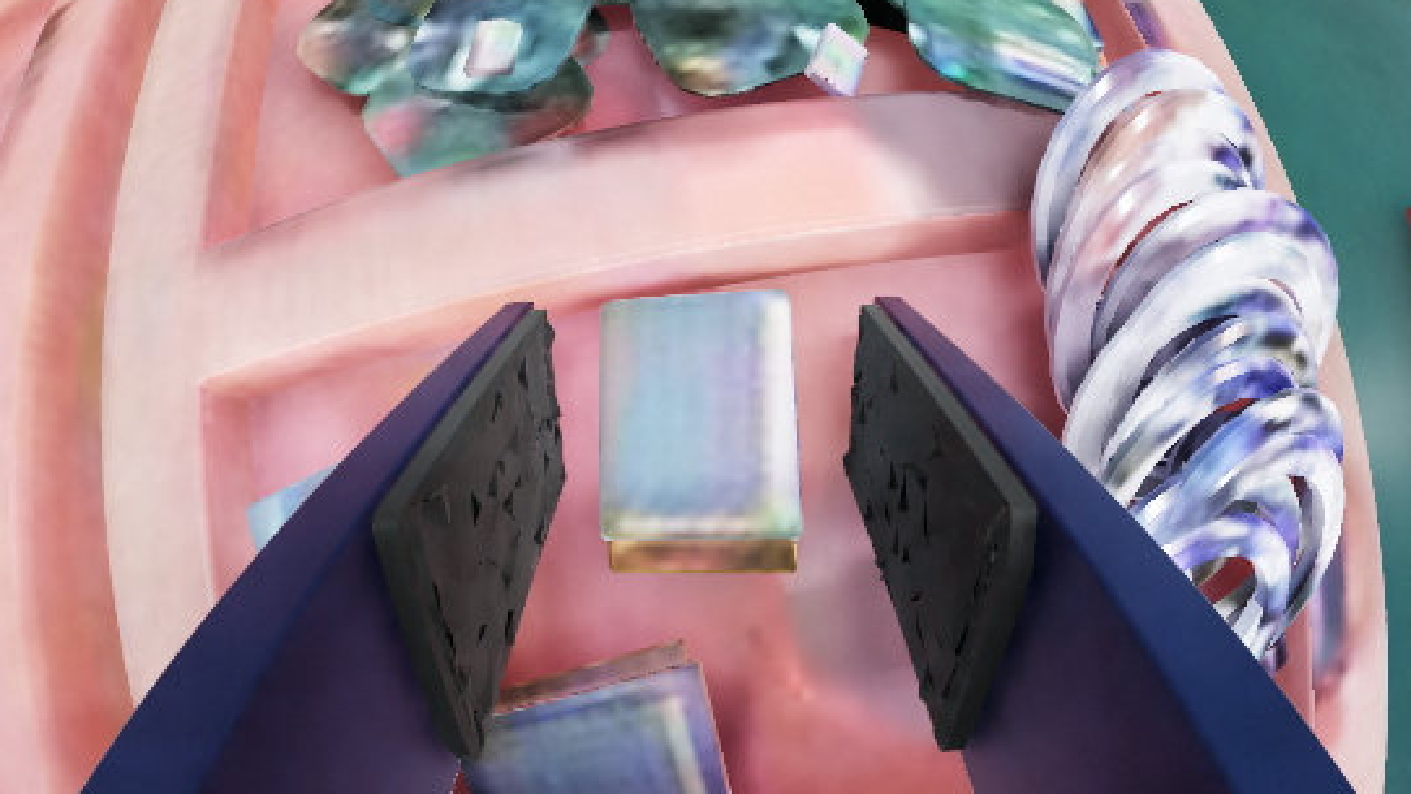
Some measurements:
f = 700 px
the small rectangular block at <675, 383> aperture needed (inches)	1
